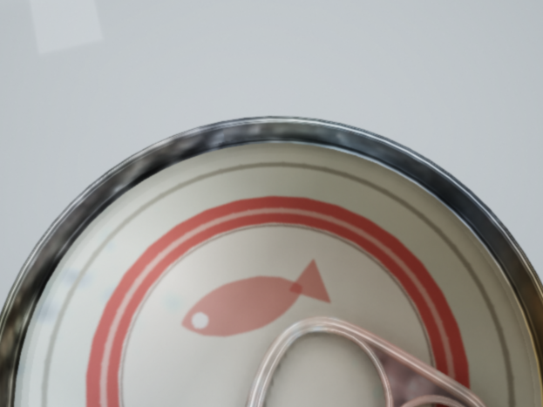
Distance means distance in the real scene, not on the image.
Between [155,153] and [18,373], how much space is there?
3.7 cm

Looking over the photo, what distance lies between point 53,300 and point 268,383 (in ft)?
0.11

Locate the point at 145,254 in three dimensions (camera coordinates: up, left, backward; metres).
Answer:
(-0.008, 0.019, -0.091)

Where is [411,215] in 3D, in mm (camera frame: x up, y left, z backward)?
(-2, -22, -94)

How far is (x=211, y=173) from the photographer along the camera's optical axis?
0.317 feet

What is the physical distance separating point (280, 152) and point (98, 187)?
0.03 metres

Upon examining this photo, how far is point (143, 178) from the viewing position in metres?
0.10

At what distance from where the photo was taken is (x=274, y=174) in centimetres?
9.6

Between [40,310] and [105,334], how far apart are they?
1.0cm

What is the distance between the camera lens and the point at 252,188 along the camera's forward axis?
0.10 metres

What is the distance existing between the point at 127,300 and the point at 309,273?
27 mm

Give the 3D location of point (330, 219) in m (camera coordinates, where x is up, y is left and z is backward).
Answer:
(-0.002, -0.009, -0.093)

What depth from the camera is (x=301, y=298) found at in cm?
8.8

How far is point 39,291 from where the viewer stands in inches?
3.50

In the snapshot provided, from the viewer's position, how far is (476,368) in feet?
0.28

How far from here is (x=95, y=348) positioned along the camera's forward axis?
0.09 meters

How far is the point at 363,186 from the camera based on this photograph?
0.10 metres
